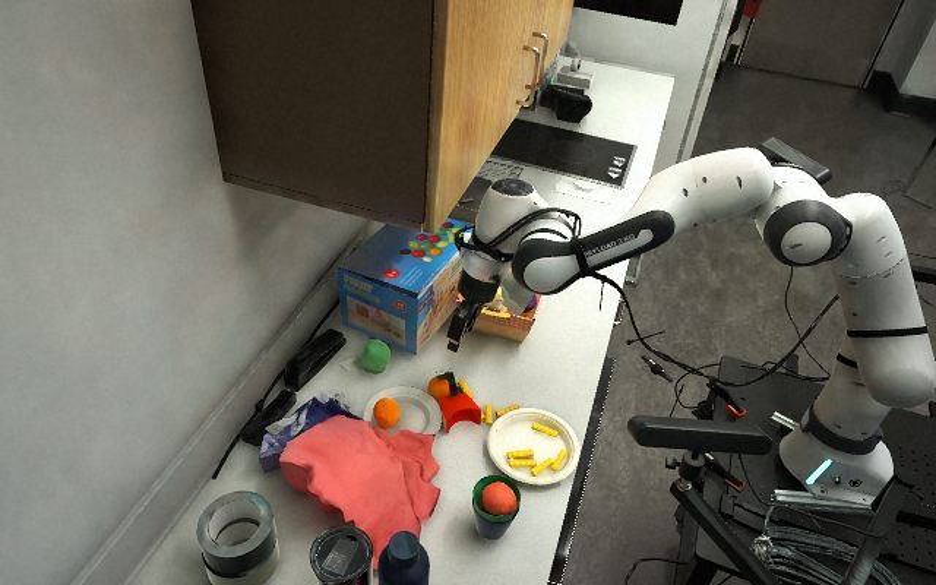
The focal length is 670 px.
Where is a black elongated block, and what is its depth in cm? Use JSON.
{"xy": [297, 370], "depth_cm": 135.6}
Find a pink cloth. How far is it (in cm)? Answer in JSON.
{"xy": [337, 449], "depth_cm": 116.6}
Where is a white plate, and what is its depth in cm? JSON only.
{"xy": [519, 435], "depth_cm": 133.5}
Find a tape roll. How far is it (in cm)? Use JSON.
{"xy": [266, 537], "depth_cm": 102.9}
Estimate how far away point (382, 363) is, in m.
1.414
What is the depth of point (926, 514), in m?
0.977
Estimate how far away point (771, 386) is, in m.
1.593
